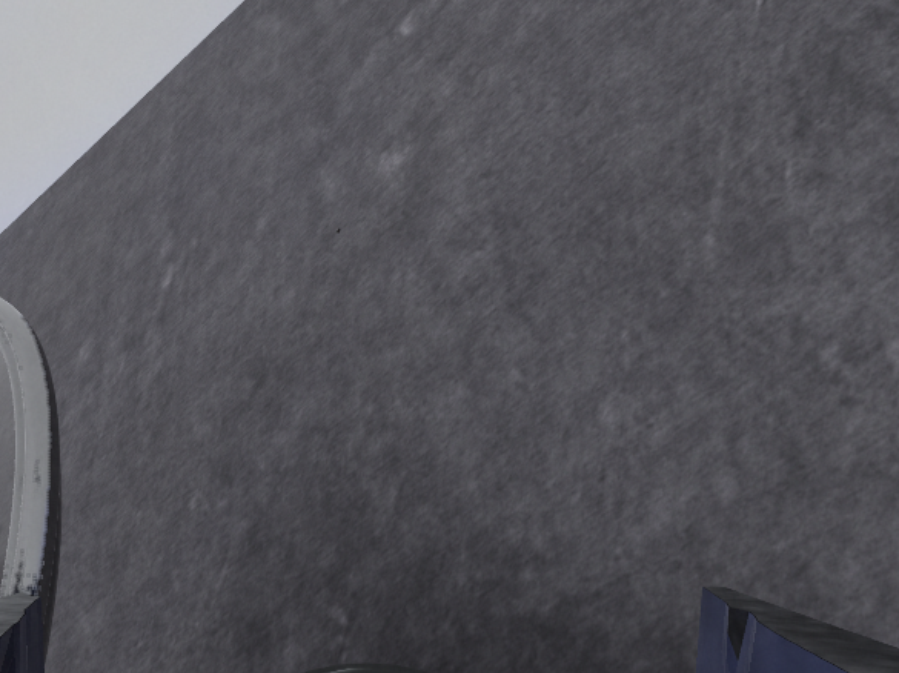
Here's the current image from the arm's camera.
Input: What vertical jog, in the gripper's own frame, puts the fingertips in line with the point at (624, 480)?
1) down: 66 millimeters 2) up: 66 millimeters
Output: 1
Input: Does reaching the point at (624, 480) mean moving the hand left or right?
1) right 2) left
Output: 1
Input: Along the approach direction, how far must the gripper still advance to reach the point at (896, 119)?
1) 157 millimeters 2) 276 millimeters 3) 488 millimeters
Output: 2
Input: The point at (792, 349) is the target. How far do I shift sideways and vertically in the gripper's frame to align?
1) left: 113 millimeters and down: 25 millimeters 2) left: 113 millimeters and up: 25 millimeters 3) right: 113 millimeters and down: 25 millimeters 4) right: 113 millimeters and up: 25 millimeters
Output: 3
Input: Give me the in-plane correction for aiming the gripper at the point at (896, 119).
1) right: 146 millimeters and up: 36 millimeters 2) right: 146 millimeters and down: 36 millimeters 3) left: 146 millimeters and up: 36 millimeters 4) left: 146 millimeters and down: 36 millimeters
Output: 1
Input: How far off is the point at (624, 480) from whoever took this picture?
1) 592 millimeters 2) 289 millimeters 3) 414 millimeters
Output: 3
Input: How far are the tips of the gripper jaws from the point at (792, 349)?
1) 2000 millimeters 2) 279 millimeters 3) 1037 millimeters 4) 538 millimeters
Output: 2
